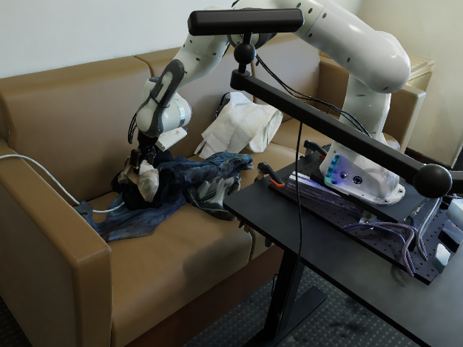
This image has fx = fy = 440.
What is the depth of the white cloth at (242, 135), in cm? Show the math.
Real span ≈ 25.7 cm
Edge pixels: (216, 118), (263, 150)
Apparent span = √((263 - 216)² + (150 - 118)²) = 57 px
Distance from the camera = focal length · real span / apparent span = 440 · 25.7 / 57 = 198.4 cm
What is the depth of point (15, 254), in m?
1.37
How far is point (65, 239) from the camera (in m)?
1.07
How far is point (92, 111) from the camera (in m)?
1.58
